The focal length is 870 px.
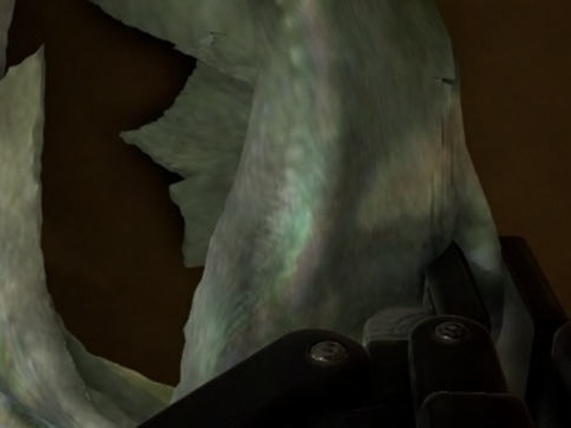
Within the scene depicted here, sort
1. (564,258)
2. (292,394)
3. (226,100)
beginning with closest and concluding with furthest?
(292,394)
(226,100)
(564,258)

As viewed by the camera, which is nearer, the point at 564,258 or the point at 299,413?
the point at 299,413

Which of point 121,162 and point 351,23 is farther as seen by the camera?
point 121,162

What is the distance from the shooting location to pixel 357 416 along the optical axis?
0.382 ft

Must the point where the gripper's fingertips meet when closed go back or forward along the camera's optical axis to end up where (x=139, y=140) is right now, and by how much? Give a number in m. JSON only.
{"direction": "forward", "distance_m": 0.066}

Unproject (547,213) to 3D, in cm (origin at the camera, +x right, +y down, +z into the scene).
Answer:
(7.5, 0.0, 24.8)

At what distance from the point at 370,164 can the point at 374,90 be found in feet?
0.038

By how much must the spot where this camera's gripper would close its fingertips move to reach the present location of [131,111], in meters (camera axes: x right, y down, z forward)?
(-0.078, -0.041, 0.072)

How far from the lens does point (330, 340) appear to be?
12.1cm

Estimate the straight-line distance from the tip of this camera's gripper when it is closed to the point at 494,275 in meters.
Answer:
0.017

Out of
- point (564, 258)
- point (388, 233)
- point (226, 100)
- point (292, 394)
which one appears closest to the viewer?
point (292, 394)

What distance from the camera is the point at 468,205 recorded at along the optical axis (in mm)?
161

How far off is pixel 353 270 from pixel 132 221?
12.4cm

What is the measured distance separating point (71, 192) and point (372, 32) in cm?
14.2

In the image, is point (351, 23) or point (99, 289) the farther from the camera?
point (99, 289)

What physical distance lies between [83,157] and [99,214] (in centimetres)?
1.7

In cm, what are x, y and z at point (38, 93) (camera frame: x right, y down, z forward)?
(-4.4, -2.1, 15.5)

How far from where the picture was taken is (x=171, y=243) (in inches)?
10.03

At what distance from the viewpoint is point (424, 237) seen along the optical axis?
14.7 cm

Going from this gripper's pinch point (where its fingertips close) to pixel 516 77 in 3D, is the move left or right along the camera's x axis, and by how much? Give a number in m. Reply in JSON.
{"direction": "right", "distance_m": 0.027}

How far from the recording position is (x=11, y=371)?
0.153 meters

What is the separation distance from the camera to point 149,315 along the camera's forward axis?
26.4 cm

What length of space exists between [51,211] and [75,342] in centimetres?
8.8

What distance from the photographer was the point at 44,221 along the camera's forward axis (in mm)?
255

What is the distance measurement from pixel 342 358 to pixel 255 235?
30 millimetres

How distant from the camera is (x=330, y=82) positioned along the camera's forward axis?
12.7 centimetres

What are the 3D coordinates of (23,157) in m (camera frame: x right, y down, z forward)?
(-0.046, -0.010, 0.153)
